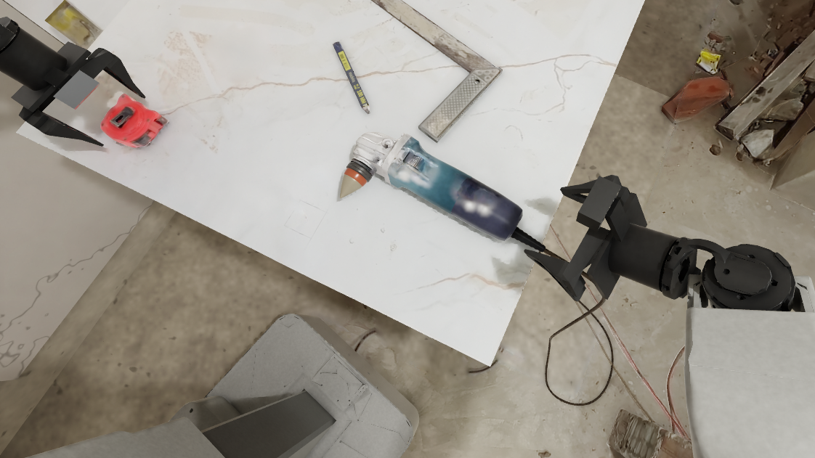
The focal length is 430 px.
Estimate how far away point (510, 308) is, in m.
0.623
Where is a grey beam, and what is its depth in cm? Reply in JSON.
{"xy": [776, 78], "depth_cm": 161.6}
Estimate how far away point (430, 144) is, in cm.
69.6
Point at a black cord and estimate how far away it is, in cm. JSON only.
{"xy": [602, 300], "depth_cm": 67.9}
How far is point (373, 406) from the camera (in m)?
1.156
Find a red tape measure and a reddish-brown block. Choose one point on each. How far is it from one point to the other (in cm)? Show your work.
Red tape measure: at (126, 126), depth ≈ 65.8 cm
Reddish-brown block: at (693, 101), depth ≈ 163.5 cm
Gap across the image ≈ 140.6 cm
Depth gap = 163.5 - 65.8 = 97.7 cm
Total distance = √(gap across the image² + depth gap²) = √(140.6² + 97.7²) = 171.2 cm
